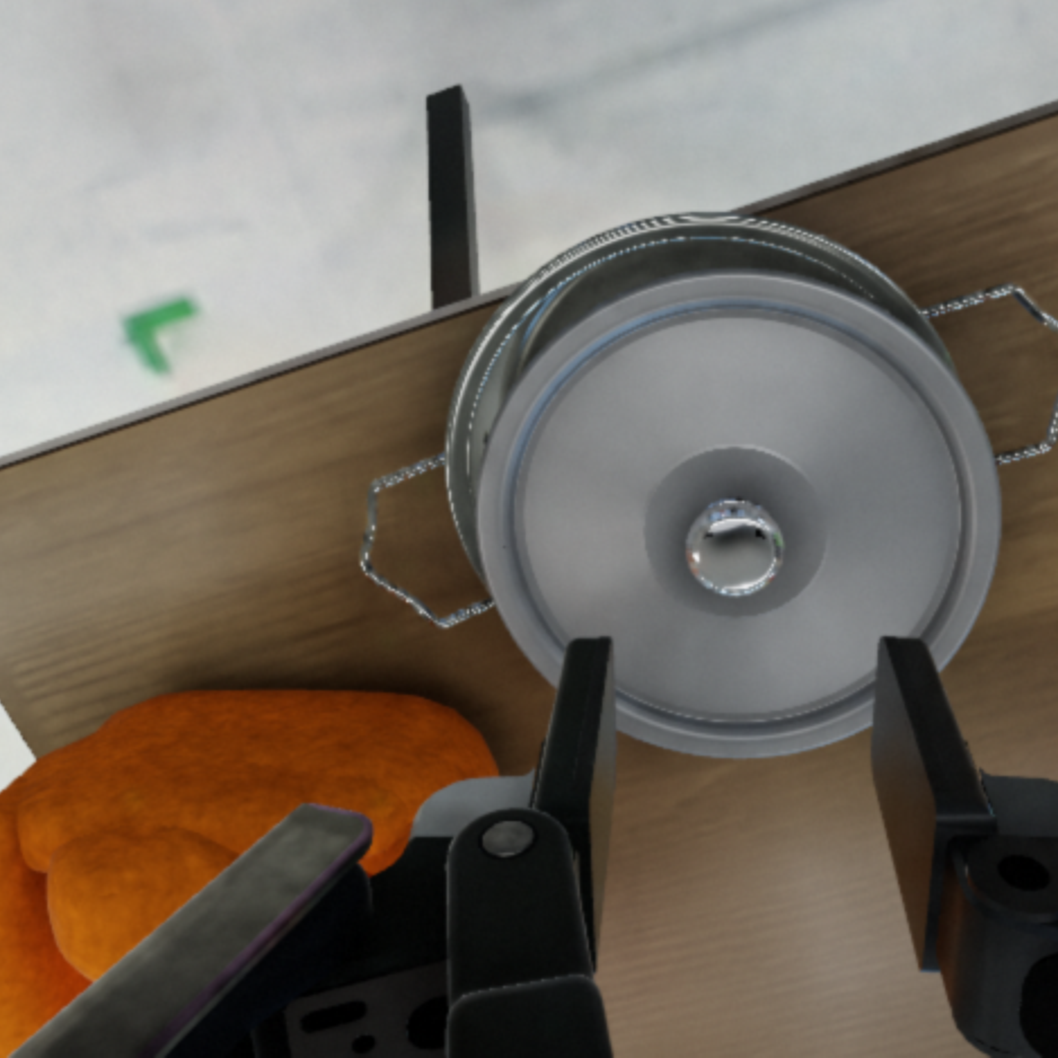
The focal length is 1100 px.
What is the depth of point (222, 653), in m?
0.26
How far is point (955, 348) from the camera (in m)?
0.23
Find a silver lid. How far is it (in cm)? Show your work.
Pixel: (704, 447)
Opposite edges: (476, 513), (1001, 513)
Size in pixels = 1001 - 476 = 525 px
True size ~ 9.8 cm
Depth = focal length * true size / size in pixels = 1100 * 9.8 / 525 = 20.5 cm
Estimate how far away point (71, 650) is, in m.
0.26
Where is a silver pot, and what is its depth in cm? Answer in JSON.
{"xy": [540, 316], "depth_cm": 22.7}
